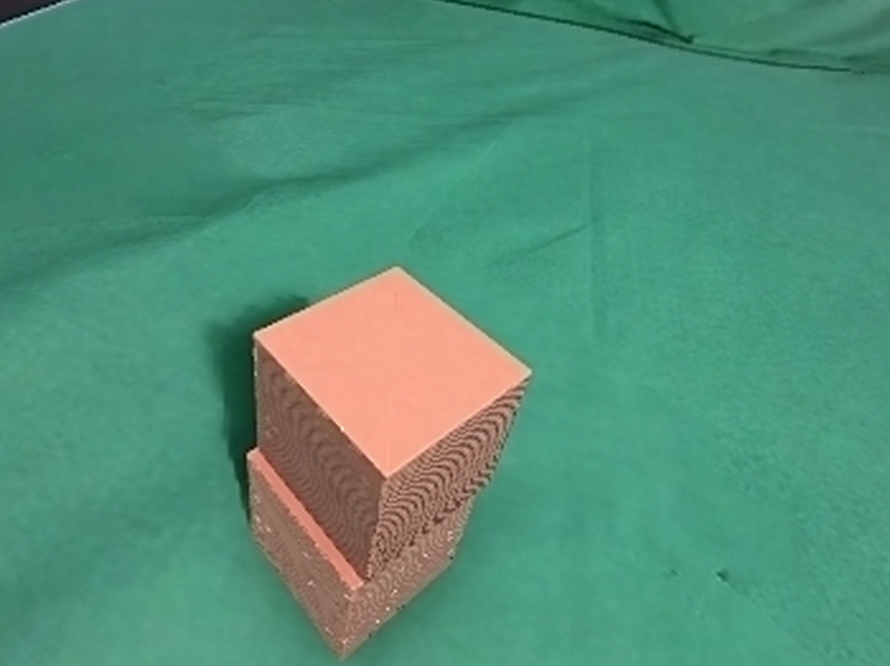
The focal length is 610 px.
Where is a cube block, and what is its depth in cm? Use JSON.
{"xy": [354, 410], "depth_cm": 8.1}
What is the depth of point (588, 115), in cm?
32.3
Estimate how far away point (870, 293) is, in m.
0.222
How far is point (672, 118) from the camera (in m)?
0.334
